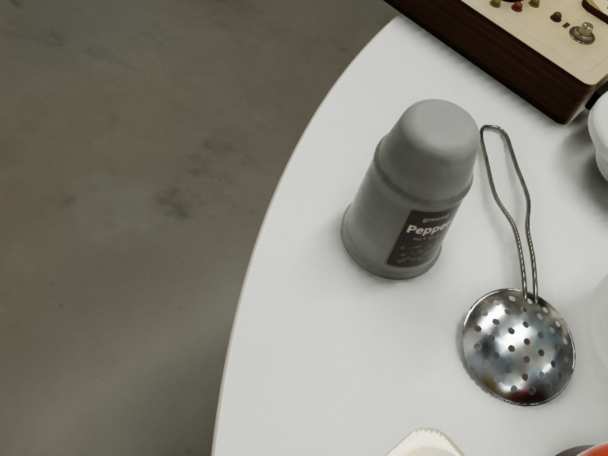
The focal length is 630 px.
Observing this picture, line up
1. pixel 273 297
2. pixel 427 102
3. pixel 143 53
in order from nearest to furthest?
pixel 427 102
pixel 273 297
pixel 143 53

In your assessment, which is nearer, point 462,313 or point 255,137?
point 462,313

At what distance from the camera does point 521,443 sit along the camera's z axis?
0.232m

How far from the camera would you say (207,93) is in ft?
4.360

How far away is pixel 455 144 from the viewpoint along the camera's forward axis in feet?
0.696

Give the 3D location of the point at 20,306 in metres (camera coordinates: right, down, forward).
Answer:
(-0.455, 0.126, 1.003)

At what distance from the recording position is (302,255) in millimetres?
264

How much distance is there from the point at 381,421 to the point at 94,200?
1.002 m

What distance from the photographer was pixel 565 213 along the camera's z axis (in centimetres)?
30.0

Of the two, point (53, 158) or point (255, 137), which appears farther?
point (255, 137)

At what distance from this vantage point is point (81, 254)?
1.072 meters

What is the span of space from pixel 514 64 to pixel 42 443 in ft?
2.760

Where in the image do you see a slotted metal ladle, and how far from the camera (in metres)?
(474, 364), 0.243 metres

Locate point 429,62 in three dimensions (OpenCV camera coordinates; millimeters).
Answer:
(70, -92, 347)

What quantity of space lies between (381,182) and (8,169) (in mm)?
1082

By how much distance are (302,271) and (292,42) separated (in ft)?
4.208

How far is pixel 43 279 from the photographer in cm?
103.6

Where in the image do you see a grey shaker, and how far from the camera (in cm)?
(433, 148), 21.1 cm

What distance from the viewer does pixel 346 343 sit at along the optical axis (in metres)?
0.245
